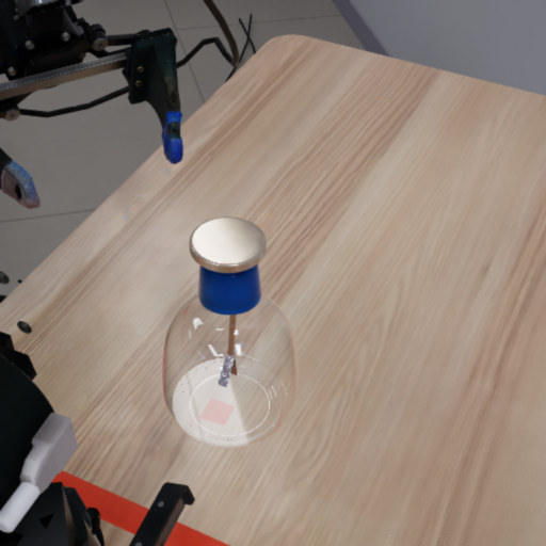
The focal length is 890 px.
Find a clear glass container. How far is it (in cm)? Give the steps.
Location: (222, 400)
Endpoints: (162, 370), (298, 370)
Size in pixels = 298 - 162 = 136 px
True size ≈ 9.2 cm
Distance = focal length · true size / size in pixels = 890 · 9.2 / 136 = 60.2 cm
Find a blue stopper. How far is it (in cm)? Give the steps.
Location: (227, 238)
Endpoints: (228, 216), (228, 314)
Size in pixels = 314 - 216 = 98 px
True size ≈ 6.1 cm
Distance = focal length · true size / size in pixels = 890 · 6.1 / 98 = 55.4 cm
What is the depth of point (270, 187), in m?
0.845
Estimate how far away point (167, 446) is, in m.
0.618
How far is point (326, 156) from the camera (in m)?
0.887
